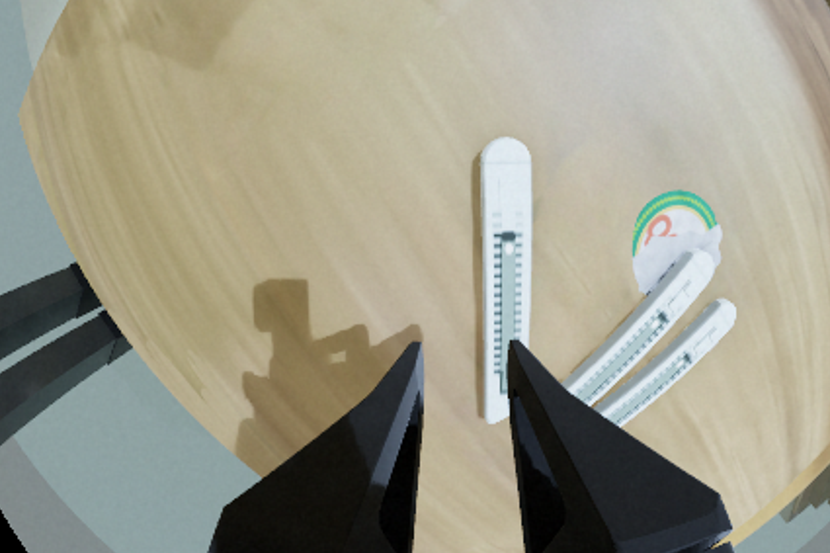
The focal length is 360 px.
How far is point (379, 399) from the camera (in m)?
0.069
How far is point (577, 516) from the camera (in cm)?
4.2
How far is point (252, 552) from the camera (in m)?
0.028
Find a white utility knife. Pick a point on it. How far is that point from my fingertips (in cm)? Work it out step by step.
Where the fingertips would meet: at (465, 355), depth: about 10.7 cm
White utility knife: at (500, 274), depth: about 16.7 cm
Forward = object depth - fingertip depth = 16.7 - 10.7 = 6.0 cm
Right of the fingertips: about 1.9 cm
Down from the fingertips: about -2.1 cm
Distance = sqrt(forward^2 + right^2 + down^2) = sqrt(6.0^2 + 1.9^2 + (-2.1)^2) = 6.6 cm
